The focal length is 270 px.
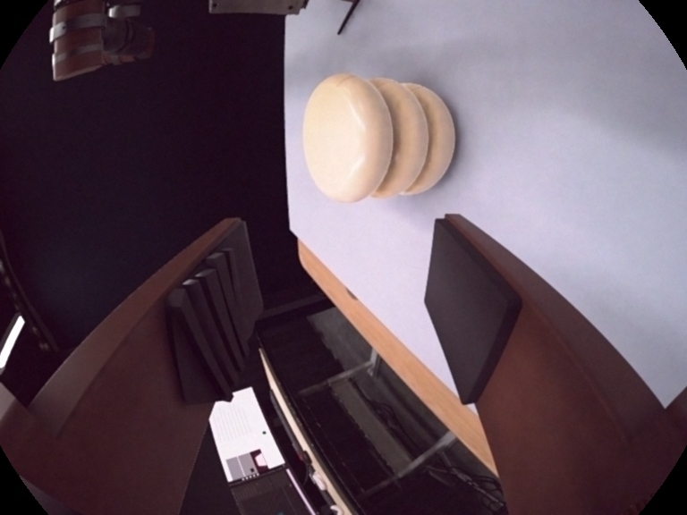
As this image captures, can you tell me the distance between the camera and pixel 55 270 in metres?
0.822

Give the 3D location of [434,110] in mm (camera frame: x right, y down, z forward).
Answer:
(68, -111, 174)

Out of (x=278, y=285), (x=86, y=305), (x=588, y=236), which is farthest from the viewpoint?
(x=278, y=285)

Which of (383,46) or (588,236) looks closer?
(588,236)

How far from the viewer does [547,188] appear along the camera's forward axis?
14.0 centimetres

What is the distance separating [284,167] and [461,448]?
188.1 centimetres

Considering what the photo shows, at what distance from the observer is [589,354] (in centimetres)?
2.0

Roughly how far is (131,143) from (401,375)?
1.344 m

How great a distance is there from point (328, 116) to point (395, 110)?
4.9 centimetres

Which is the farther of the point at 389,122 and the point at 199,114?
the point at 199,114

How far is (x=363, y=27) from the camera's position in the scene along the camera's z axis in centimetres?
23.8

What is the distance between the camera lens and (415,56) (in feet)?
0.651

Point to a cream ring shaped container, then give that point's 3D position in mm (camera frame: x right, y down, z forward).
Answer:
[391, 146], at (31, -72, 162)

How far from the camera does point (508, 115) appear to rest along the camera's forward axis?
0.148m

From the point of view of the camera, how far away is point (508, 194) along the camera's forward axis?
0.556 ft

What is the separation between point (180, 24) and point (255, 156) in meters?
0.827

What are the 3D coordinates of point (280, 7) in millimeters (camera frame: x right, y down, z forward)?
(-56, -223, 163)

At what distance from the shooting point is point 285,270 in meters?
1.775
